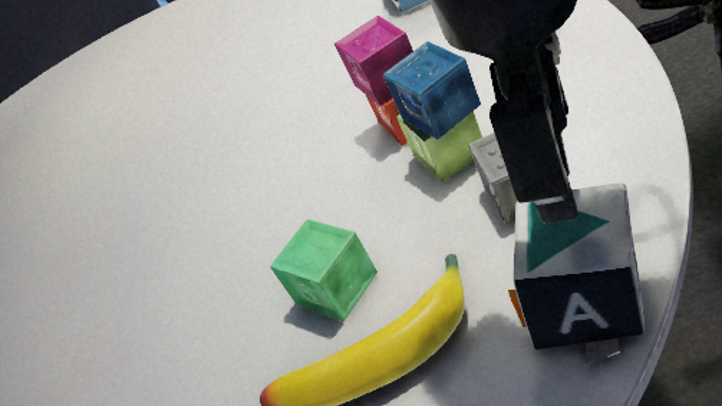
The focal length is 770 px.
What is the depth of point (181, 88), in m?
0.99
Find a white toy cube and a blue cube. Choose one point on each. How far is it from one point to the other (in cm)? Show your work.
White toy cube: pixel (584, 297), depth ≈ 50.5 cm
Blue cube: pixel (427, 95), depth ≈ 64.6 cm
Difference in the image plane ≈ 17.7 cm
Depth difference = 64.6 - 50.5 = 14.1 cm
Total distance = √(difference in the image plane² + depth difference²) = √(17.7² + 14.1²) = 22.6 cm
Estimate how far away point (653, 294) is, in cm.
55.7
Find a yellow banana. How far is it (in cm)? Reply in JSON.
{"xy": [316, 388], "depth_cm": 55.3}
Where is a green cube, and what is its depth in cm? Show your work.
Location: (323, 276)
Opposite edges: (288, 243), (362, 293)
Apparent span = √((362 - 288)² + (293 - 243)²) = 89 px
Real span ≈ 7.4 cm
Depth = focal length × real span / apparent span = 770 × 7.4 / 89 = 64.0 cm
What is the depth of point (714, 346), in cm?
131.0
